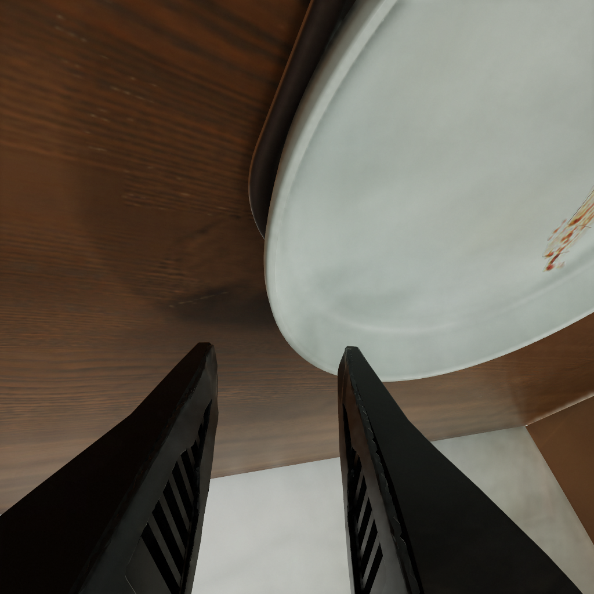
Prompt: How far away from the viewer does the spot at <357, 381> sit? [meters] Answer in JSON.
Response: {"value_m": 0.099}

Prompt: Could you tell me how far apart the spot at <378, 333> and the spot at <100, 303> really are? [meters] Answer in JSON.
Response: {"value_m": 0.106}

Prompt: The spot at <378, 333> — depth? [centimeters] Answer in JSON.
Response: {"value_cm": 18.7}

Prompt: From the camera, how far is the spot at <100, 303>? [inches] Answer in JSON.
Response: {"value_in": 6.4}

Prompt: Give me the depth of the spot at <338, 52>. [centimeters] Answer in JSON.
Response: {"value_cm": 7.6}

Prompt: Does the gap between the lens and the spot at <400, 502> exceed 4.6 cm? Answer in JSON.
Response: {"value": true}

